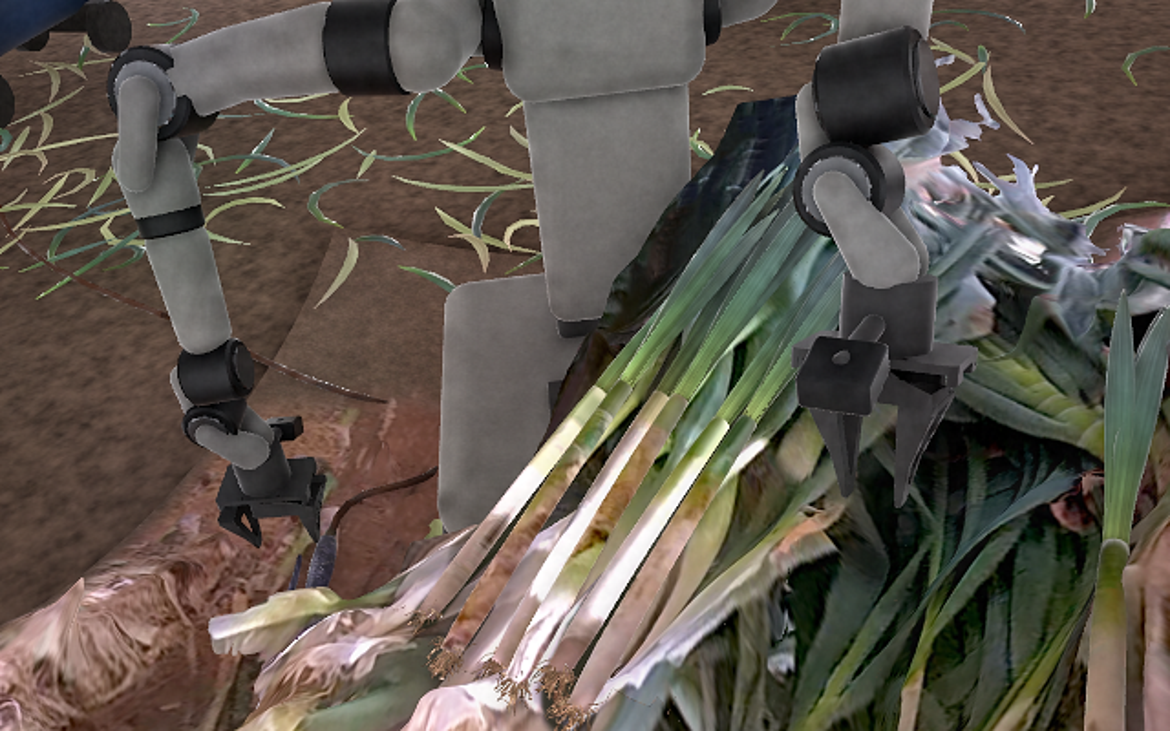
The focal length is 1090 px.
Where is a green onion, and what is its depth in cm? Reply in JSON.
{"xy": [693, 284], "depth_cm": 96.6}
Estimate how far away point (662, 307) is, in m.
0.966
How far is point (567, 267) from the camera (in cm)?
120.5
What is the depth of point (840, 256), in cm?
96.8
